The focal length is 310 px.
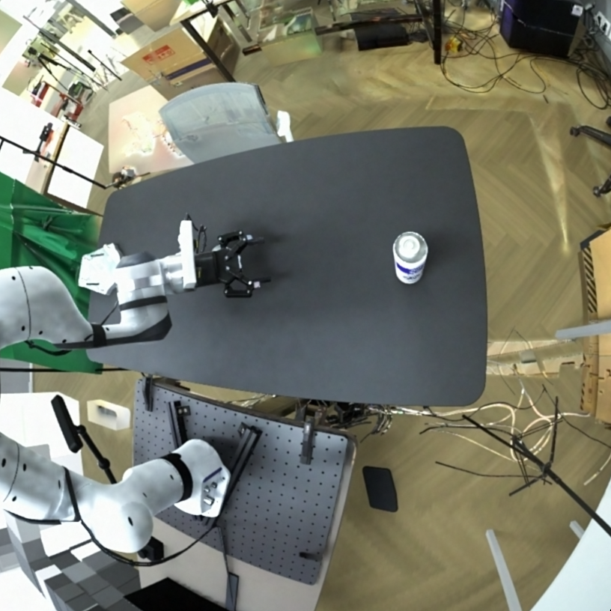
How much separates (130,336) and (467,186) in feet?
2.592

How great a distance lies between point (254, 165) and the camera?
2.703 ft

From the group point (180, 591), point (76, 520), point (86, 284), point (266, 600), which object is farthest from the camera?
point (86, 284)

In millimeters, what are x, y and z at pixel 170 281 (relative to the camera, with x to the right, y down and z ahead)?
(-283, -49, 608)

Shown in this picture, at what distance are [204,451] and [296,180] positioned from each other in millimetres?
724

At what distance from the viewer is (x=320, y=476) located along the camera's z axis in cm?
63.9

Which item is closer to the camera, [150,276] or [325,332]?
[150,276]

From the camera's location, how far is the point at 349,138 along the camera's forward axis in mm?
743

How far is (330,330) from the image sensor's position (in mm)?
701

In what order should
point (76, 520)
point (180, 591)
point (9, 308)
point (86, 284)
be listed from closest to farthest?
1. point (9, 308)
2. point (76, 520)
3. point (180, 591)
4. point (86, 284)

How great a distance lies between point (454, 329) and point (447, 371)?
9.0 centimetres

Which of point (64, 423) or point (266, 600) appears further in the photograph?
point (266, 600)

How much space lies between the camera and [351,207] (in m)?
0.719

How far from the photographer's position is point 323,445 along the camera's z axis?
64.9 cm

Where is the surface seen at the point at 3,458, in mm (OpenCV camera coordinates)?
(-388, 206, 230)

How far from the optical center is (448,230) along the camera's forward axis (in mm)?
642

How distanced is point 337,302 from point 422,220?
0.901 ft

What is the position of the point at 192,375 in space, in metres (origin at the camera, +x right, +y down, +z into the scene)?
(-0.307, 0.194, 0.801)

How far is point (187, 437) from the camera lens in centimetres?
76.4

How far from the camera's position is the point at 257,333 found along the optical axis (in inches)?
29.75

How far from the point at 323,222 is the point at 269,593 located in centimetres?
106.6

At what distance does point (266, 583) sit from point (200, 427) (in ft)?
1.724

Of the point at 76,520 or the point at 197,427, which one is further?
the point at 197,427
